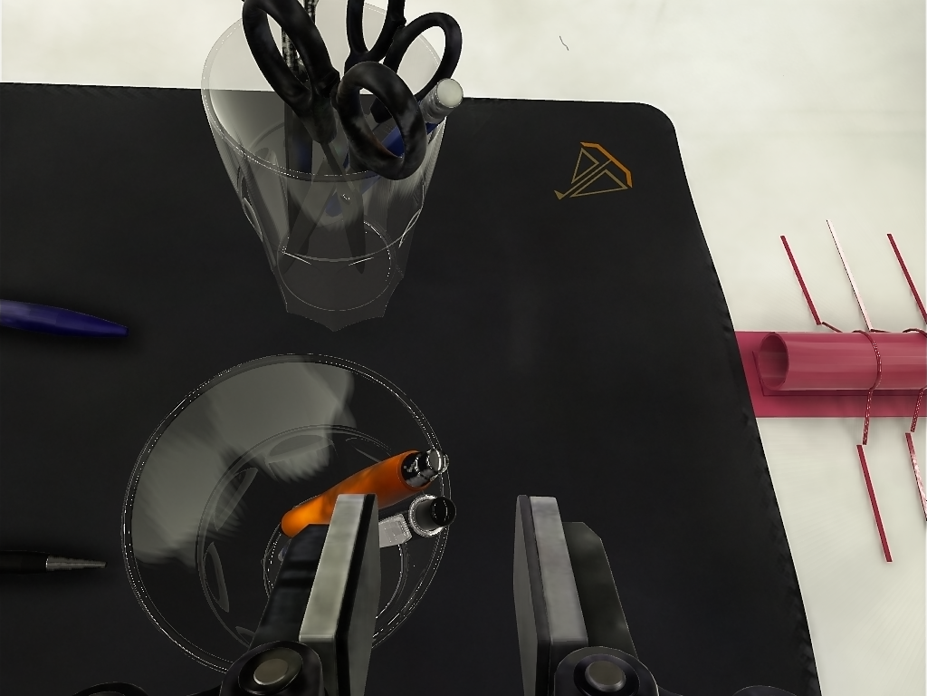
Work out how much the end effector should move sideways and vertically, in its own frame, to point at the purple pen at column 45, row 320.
Left 16.9 centimetres and down 1.9 centimetres.
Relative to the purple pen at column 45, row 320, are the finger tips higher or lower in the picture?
Lower.
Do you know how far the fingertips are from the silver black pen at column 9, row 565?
21.2 centimetres.
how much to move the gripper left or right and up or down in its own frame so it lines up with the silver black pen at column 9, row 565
Left 16.1 centimetres and down 8.8 centimetres.
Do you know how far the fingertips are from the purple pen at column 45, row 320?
24.4 centimetres.
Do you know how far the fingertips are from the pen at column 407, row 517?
3.8 centimetres.
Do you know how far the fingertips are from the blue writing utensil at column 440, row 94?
10.6 centimetres.
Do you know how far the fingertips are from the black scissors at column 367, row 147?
12.7 centimetres.
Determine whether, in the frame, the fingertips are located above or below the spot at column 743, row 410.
Below.
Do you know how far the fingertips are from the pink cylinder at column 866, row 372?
26.8 centimetres.
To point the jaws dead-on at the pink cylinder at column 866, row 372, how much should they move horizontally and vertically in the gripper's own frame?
Right 18.3 centimetres and down 4.9 centimetres.
